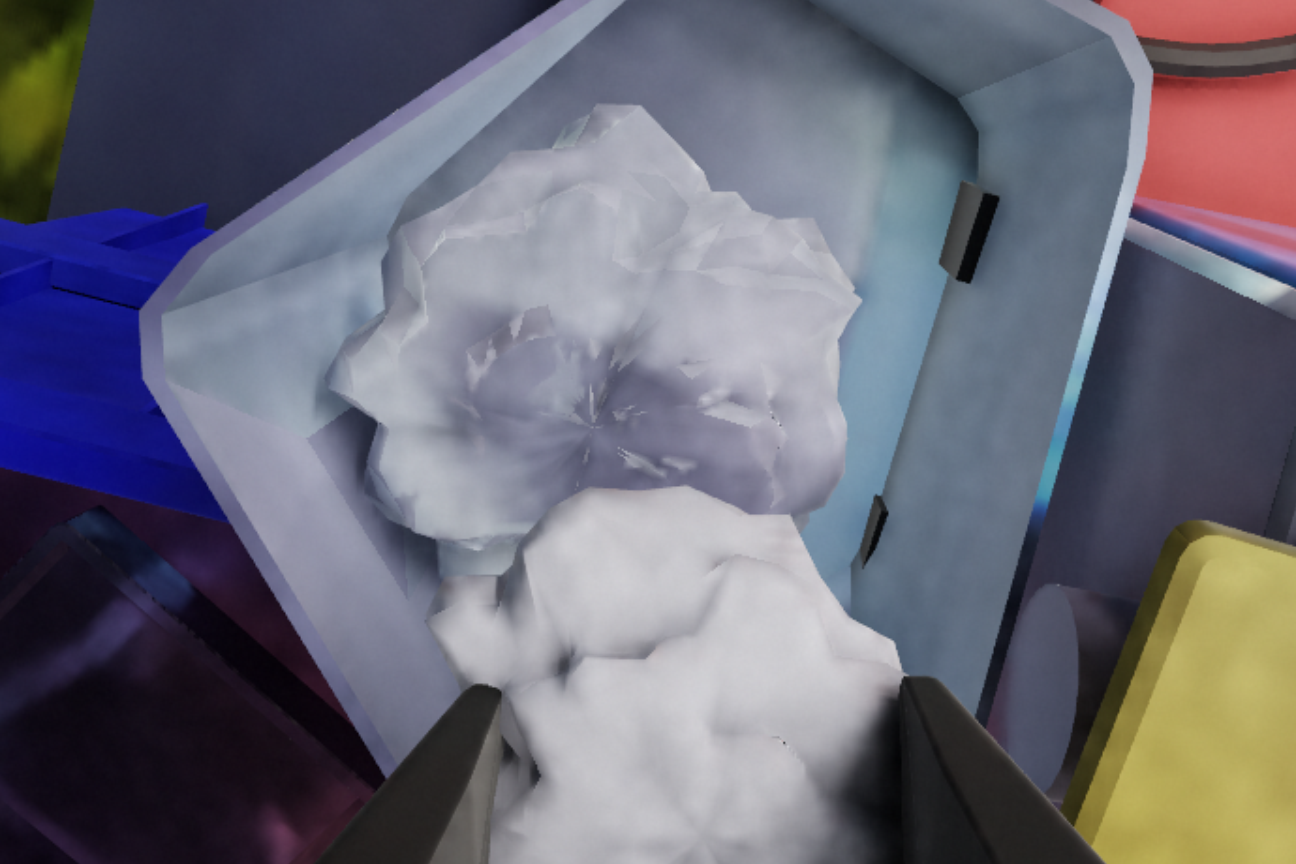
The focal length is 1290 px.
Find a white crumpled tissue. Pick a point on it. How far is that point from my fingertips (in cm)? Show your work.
Where the fingertips would meet: at (699, 737), depth ≈ 11.0 cm
White crumpled tissue: at (677, 808), depth ≈ 10.0 cm
Forward = object depth − fingertip depth = 10.0 − 11.0 = -1.0 cm
Right of the fingertips ≈ -0.2 cm
Down from the fingertips ≈ 0.2 cm
Total distance = √(forward² + right² + down²) = √((-1.0)² + (-0.2)² + 0.2²) = 1.0 cm
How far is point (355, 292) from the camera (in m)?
0.22
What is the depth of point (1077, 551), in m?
0.17
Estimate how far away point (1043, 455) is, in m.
0.17
